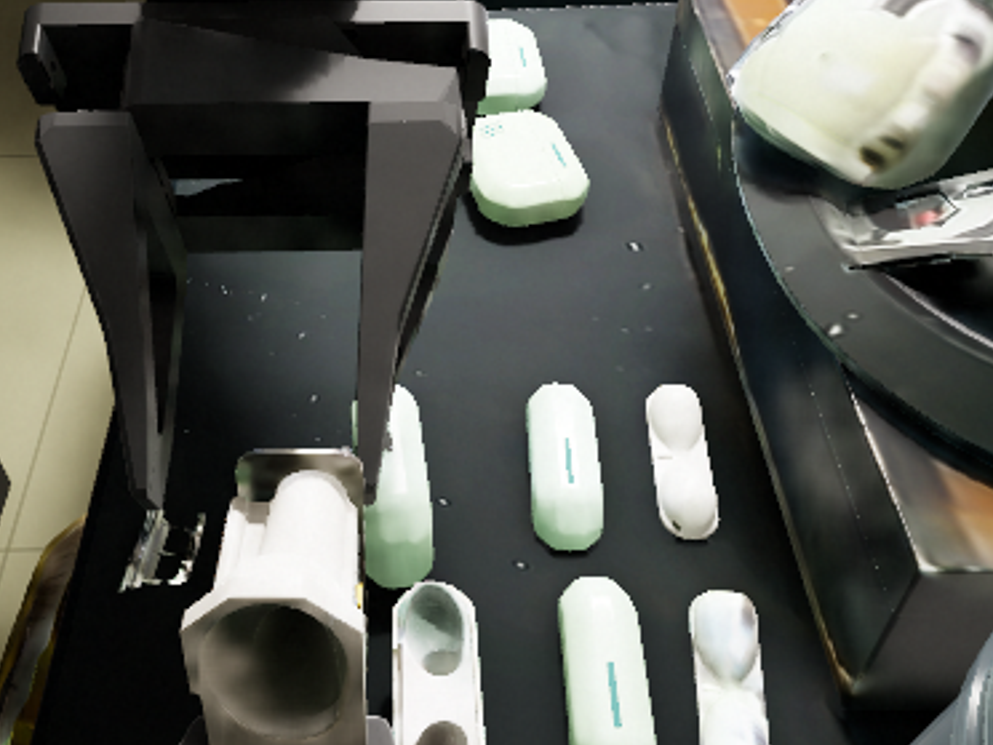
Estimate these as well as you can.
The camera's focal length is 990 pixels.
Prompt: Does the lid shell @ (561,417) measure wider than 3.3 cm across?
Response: no

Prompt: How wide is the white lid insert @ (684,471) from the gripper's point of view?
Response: Looks like 1.7 cm.

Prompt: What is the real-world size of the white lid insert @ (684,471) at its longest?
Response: Probably 5.0 cm.

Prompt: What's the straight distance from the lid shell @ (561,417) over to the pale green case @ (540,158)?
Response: I'd say 12.4 cm.

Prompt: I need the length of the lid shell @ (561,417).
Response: Estimated 5.3 cm.

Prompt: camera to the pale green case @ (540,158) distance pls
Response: 39.2 cm.

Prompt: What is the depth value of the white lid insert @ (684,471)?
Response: Approximately 29.8 cm.

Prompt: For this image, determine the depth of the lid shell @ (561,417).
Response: Approximately 31.0 cm.

